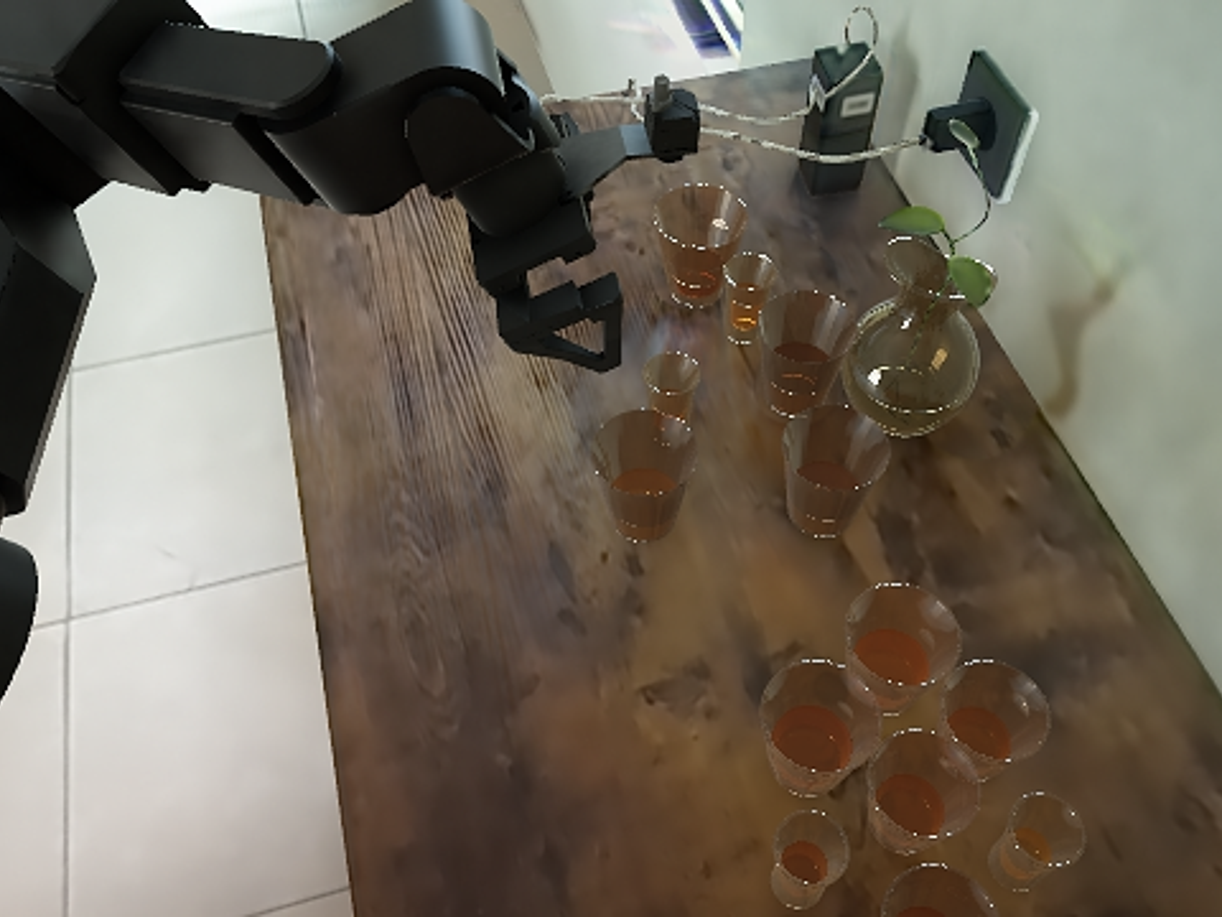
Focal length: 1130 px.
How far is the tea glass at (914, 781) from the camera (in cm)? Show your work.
True span ≈ 6.7 cm
Endpoints: (891, 735), (943, 840)
Span in the image = √((943 - 891)² + (840 - 735)²) = 117 px
Distance from the camera = focal length × true span / span in the image = 1130 × 6.7 / 117 = 64.7 cm
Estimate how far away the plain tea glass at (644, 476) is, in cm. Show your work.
True span ≈ 9.9 cm
Endpoints: (644, 410), (644, 542)
Span in the image = 542 - 410 = 132 px
Distance from the camera = focal length × true span / span in the image = 1130 × 9.9 / 132 = 84.8 cm
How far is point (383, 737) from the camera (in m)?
0.765
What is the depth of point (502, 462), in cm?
90.2
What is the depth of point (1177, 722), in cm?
77.4
